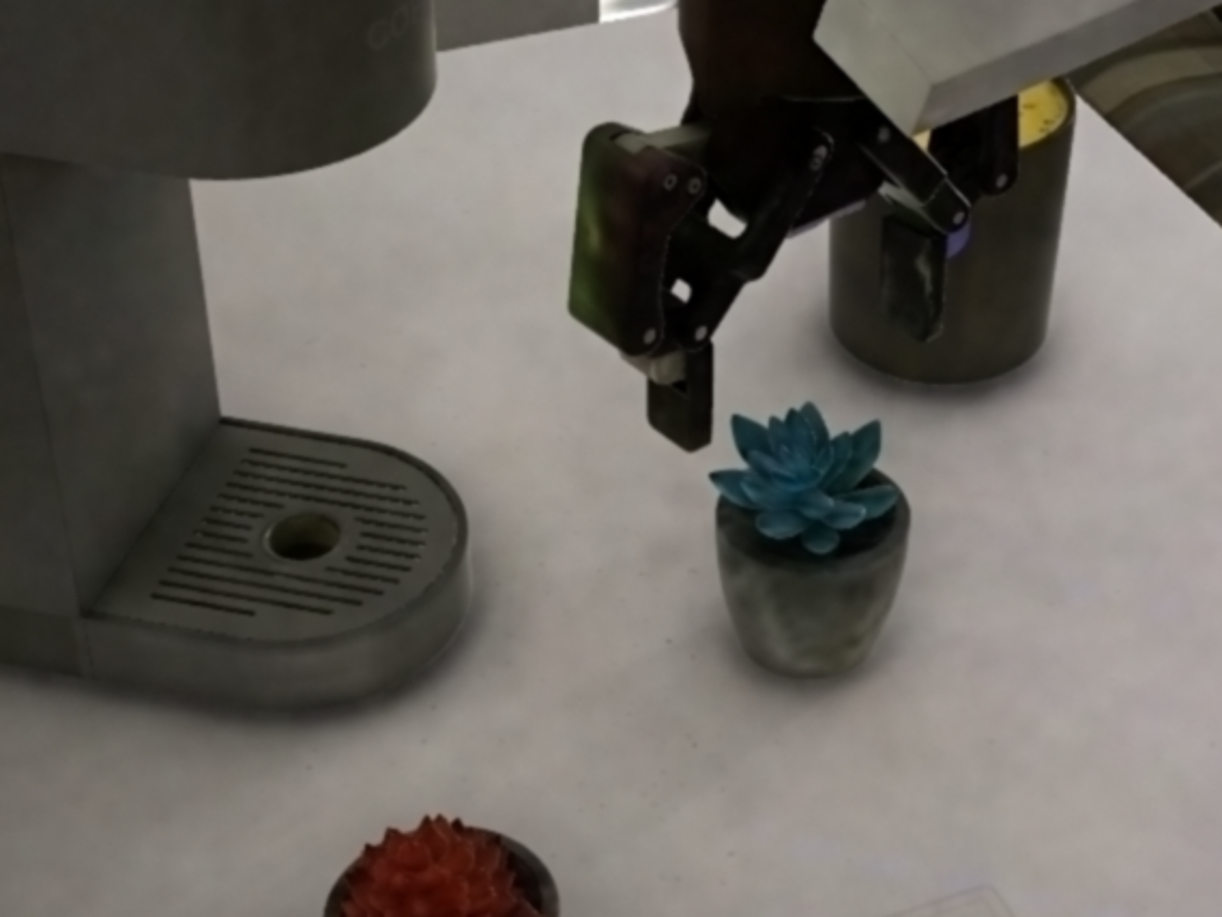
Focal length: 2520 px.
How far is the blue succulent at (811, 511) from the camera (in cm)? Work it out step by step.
Actual size ≈ 8.8 cm
Opposite edges: (801, 406), (827, 678)
Size in the image = √((827 - 801)² + (678 - 406)²) = 273 px
Distance from the camera = focal length · actual size / size in the image = 2520 · 8.8 / 273 = 81.2 cm
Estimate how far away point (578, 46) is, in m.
1.14
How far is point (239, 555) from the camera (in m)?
0.82
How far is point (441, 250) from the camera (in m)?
1.00
